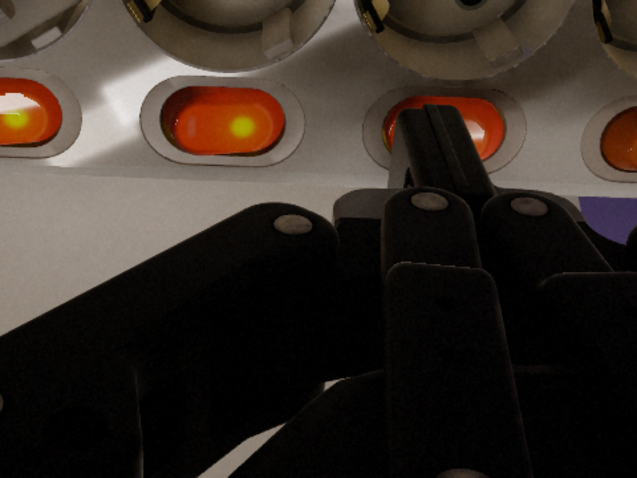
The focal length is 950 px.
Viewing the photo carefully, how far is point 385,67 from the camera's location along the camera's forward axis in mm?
174

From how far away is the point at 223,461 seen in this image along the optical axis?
0.275m

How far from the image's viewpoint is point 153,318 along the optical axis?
10.1 cm

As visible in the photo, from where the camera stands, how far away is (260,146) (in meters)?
0.179

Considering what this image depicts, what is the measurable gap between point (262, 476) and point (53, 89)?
0.110 meters

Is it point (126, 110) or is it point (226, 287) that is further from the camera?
point (126, 110)

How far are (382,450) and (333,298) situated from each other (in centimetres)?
3.4

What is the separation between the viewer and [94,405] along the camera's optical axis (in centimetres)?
8.8

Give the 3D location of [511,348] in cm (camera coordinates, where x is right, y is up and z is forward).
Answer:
(2.6, -1.5, 13.2)

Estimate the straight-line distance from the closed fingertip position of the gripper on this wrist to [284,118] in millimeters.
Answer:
27

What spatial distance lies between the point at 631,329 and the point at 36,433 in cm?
5.9

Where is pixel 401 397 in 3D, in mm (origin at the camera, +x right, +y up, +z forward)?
(7, -14, 85)

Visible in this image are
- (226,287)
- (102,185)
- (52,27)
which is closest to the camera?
(226,287)

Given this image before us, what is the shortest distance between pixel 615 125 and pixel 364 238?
0.244ft

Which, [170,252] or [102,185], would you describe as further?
[102,185]

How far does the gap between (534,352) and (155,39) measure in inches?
3.71

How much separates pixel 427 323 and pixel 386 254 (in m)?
0.022

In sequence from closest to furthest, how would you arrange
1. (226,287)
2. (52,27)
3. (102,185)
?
(226,287) < (52,27) < (102,185)

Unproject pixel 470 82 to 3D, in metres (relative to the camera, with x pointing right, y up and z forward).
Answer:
(0.028, 0.029, 0.176)

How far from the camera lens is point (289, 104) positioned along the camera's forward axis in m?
0.177

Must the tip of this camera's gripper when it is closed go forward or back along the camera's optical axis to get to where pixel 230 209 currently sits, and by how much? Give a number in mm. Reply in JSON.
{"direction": "forward", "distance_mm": 61}

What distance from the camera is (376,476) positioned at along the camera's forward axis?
0.085 metres

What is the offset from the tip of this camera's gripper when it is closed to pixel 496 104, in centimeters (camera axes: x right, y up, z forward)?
(1.5, 1.0, 0.7)

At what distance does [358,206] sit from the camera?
13.8cm

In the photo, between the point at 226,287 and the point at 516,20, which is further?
the point at 516,20

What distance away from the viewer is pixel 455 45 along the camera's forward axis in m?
0.190

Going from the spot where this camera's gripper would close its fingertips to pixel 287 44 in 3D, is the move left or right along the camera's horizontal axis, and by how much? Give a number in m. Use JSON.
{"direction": "left", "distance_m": 0.024}
